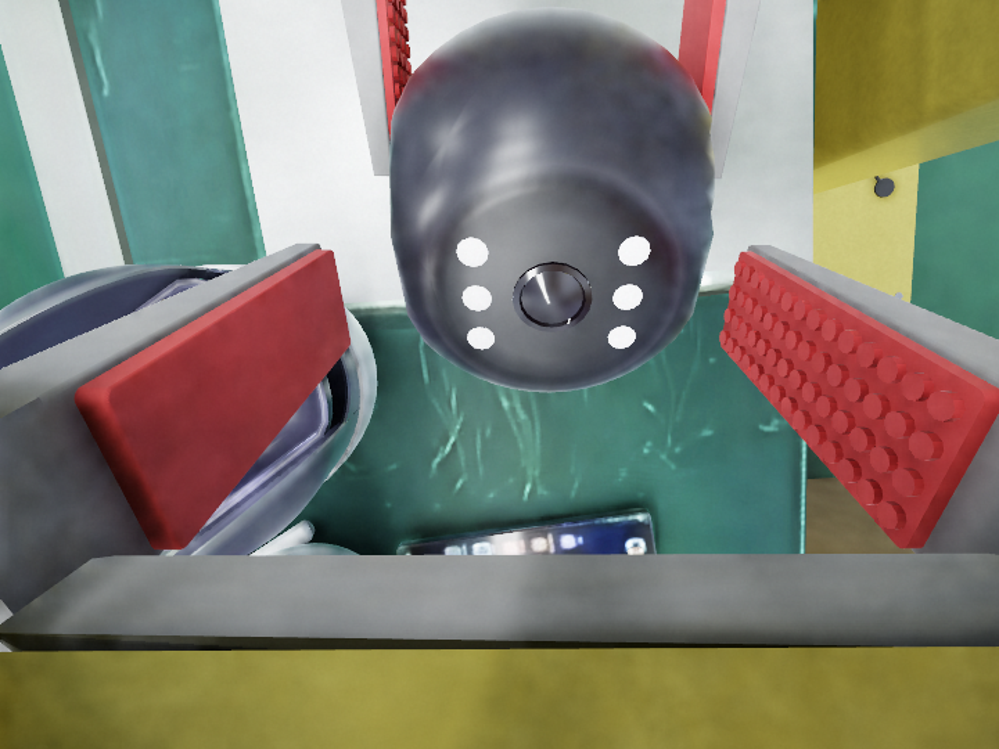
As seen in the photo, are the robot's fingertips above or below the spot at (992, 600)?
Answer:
Above.
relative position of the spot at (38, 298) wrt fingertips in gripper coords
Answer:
13.7 cm to the left, then 1.0 cm down, then 1.7 cm forward.
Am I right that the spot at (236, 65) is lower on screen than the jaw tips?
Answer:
No.
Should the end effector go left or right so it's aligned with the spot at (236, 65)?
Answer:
Left.
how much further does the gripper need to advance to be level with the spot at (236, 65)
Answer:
19.7 cm.
